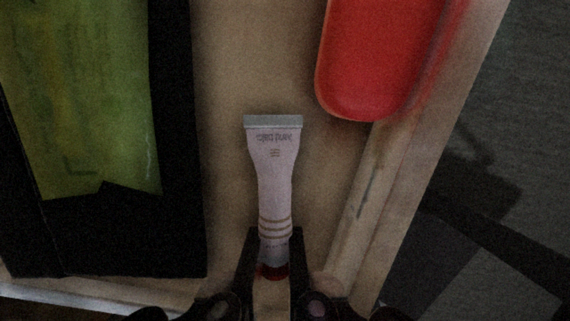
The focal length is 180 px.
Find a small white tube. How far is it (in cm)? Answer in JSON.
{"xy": [267, 136], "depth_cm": 7.7}
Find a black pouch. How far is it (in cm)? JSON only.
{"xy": [141, 236], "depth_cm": 9.4}
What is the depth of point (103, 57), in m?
0.070
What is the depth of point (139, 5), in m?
0.068
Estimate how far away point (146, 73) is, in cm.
7.4
